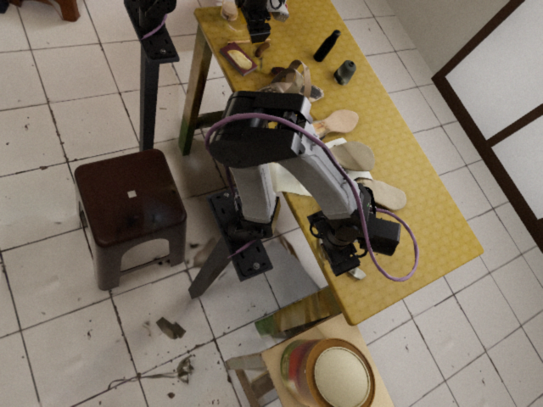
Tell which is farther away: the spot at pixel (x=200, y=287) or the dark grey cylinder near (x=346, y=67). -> Of the two, the spot at pixel (x=200, y=287) and the dark grey cylinder near (x=346, y=67), the farther is the spot at pixel (x=200, y=287).
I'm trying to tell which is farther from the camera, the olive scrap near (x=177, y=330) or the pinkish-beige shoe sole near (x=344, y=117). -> In this photo, of the olive scrap near (x=177, y=330) and the pinkish-beige shoe sole near (x=344, y=117), the more distant one is the olive scrap.
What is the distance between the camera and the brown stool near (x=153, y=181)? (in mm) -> Along the camera's viewing axis, the brown stool near (x=153, y=181) is 1183 mm out.
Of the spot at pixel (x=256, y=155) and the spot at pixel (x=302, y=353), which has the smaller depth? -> Depth-wise, of the spot at pixel (x=256, y=155) and the spot at pixel (x=302, y=353), the nearer is the spot at pixel (x=256, y=155).
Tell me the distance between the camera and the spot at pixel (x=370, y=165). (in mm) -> The spot at pixel (x=370, y=165) sits 1032 mm from the camera.
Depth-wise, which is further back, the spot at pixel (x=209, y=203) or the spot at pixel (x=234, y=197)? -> Of the spot at pixel (x=209, y=203) and the spot at pixel (x=234, y=197), the camera is farther from the spot at pixel (x=209, y=203).
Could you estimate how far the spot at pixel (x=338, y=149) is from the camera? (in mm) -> The distance from the camera to the spot at pixel (x=338, y=149) is 1020 mm.
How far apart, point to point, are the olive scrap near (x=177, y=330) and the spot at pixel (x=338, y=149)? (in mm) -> Going straight from the olive scrap near (x=177, y=330) to the spot at pixel (x=338, y=149) covers 937 mm.
